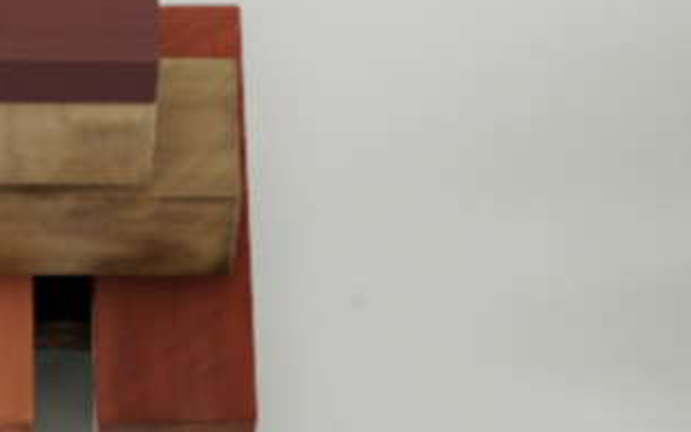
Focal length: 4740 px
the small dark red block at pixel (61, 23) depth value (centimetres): 80.3
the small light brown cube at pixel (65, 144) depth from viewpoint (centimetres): 82.6
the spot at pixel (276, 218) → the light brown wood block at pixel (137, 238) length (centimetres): 7.6
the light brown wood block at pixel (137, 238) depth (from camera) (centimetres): 85.2
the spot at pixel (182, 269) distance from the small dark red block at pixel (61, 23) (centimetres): 7.5
